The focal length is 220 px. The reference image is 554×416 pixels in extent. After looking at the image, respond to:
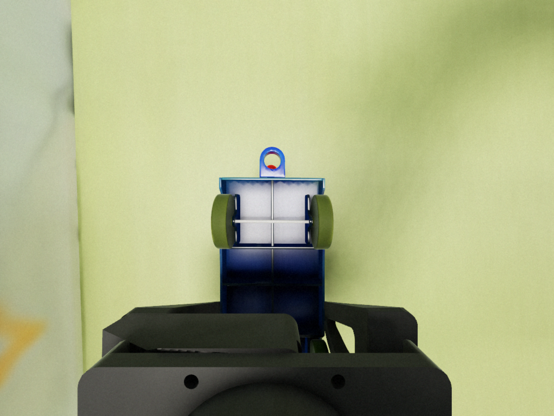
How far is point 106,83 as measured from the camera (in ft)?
0.796

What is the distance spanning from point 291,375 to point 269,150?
0.425 ft

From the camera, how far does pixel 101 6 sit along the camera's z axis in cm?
24.3

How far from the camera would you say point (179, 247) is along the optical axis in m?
0.242

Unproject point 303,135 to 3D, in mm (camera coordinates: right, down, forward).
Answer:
(29, -81, 244)

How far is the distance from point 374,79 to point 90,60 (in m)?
0.318

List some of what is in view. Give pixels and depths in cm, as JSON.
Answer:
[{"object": "blue toy carriage", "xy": [258, 216], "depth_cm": 16.5}]

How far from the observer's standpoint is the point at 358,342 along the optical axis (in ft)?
0.318

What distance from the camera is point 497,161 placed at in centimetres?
24.6

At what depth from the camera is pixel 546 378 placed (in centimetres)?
24.4

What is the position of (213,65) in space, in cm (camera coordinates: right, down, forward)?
(-7.0, -15.9, 24.4)

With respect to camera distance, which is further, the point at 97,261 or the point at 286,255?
the point at 97,261

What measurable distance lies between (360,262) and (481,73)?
254mm

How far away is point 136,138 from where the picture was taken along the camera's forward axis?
242 millimetres

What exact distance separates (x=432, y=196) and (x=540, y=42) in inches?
8.46

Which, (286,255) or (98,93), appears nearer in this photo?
(286,255)

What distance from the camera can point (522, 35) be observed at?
24.8 cm

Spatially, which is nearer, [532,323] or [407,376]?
[407,376]
